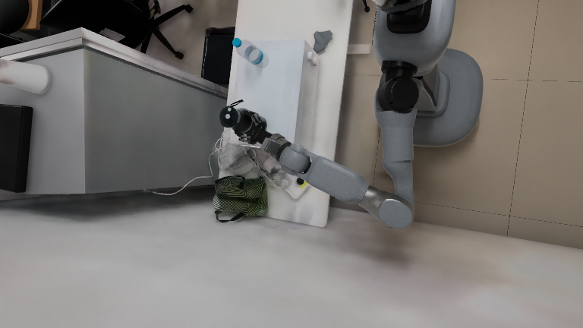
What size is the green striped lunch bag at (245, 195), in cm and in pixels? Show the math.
Real size ≈ 26.8 cm
Edge pixels: (213, 201), (267, 192)
Size in pixels = √((267 - 213)² + (201 - 192)²) = 55 px
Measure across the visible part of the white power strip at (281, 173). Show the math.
Real size ≈ 24.5 cm
Edge pixels: (266, 160), (303, 192)
Size in pixels = √((303 - 266)² + (192 - 160)²) = 49 px
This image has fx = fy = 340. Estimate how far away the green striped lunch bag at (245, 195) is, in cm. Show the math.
Distance = focal length · real size / size in pixels = 340 · 26.8 / 55 = 165.7 cm
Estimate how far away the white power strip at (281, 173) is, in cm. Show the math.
Distance = focal length · real size / size in pixels = 340 · 24.5 / 49 = 170.0 cm
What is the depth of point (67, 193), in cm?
114.9
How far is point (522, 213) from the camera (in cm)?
196.4
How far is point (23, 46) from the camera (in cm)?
123.6
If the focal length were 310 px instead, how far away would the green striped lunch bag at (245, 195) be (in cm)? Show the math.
Distance = focal length · real size / size in pixels = 310 · 26.8 / 55 = 151.1 cm
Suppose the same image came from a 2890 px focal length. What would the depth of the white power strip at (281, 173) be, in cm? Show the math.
Distance = focal length · real size / size in pixels = 2890 · 24.5 / 49 = 1445.0 cm
